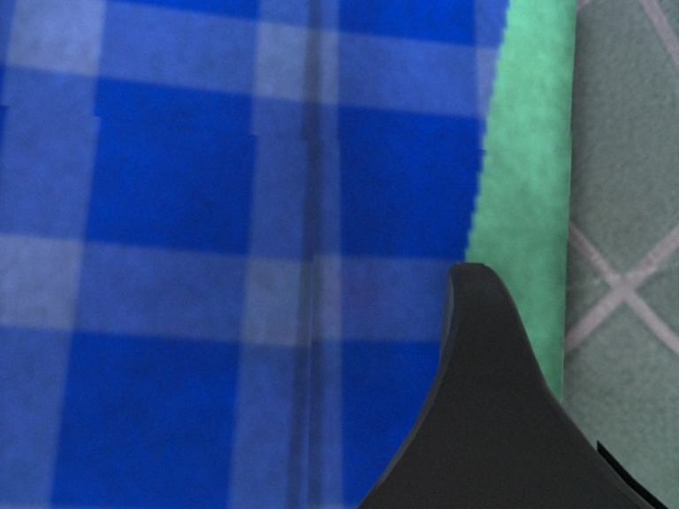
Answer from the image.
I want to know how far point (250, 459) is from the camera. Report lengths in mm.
121
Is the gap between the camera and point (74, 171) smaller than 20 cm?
yes
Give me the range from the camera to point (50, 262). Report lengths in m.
0.121
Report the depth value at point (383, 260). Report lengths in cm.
13.2
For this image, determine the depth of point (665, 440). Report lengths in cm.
14.1
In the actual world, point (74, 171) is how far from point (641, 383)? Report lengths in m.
0.104
